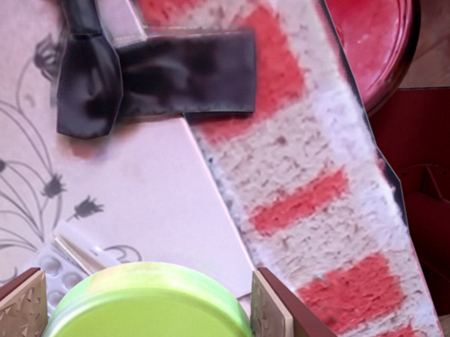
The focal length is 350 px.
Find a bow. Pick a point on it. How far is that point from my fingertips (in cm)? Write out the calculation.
Where the fingertips would meet: pixel (149, 298), depth ≈ 12.9 cm
Bow: pixel (87, 70), depth ≈ 21.5 cm
Ahead = object depth - fingertip depth = 21.5 - 12.9 = 8.6 cm
Right of the fingertips ≈ -4.4 cm
Down from the fingertips ≈ -11.9 cm
Distance = sqrt(ahead^2 + right^2 + down^2) = sqrt(8.6^2 + (-4.4)^2 + (-11.9)^2) = 15.3 cm
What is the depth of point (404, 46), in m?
0.611
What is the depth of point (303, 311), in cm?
9.0
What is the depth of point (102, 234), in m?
0.267
